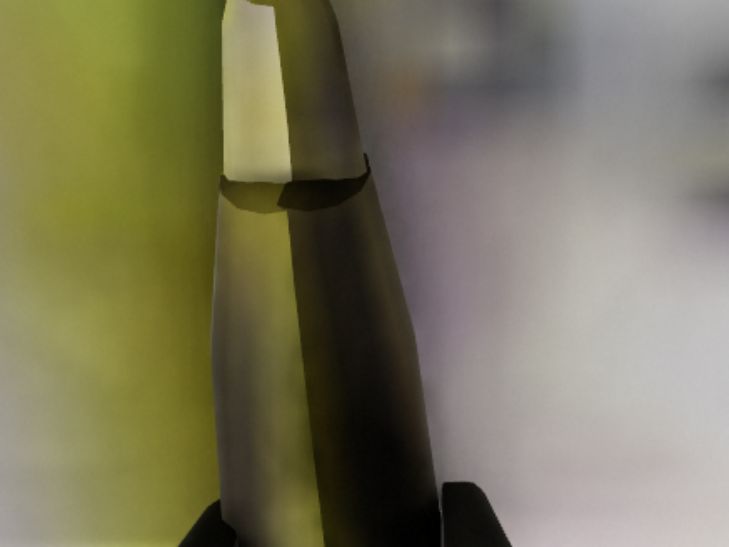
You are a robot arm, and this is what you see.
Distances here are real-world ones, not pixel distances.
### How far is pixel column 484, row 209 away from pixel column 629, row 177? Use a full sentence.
Measured point to point, pixel column 484, row 209 and pixel column 629, row 177 are 12 millimeters apart.

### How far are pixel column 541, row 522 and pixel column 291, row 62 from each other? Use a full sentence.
The estimated distance from pixel column 291, row 62 to pixel column 541, row 522 is 57 millimeters.

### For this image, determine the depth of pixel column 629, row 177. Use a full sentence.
The z-distance from the camera to pixel column 629, row 177 is 107 millimeters.

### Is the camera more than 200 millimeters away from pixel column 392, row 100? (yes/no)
No

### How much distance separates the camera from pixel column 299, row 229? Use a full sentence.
The z-distance from the camera to pixel column 299, row 229 is 96 millimeters.

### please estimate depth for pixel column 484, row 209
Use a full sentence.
From the viewpoint of this photo, pixel column 484, row 209 is 109 millimeters away.

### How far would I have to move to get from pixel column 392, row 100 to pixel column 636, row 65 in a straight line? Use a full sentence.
Pixel column 392, row 100 and pixel column 636, row 65 are 18 millimeters apart.

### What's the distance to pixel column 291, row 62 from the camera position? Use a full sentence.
As far as I can tell, pixel column 291, row 62 is 92 millimeters from the camera.

